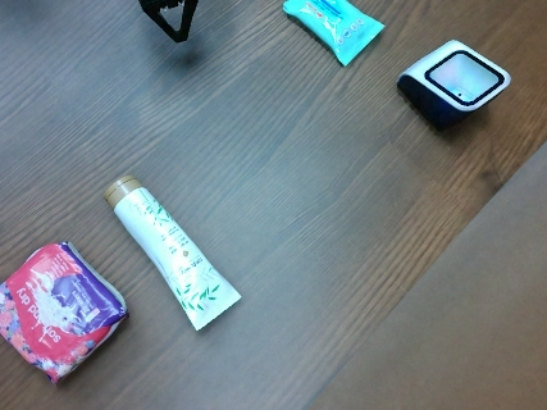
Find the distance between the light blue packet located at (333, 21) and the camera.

77.0cm

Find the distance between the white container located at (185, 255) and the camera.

66.1cm

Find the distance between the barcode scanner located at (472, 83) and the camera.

73.1cm

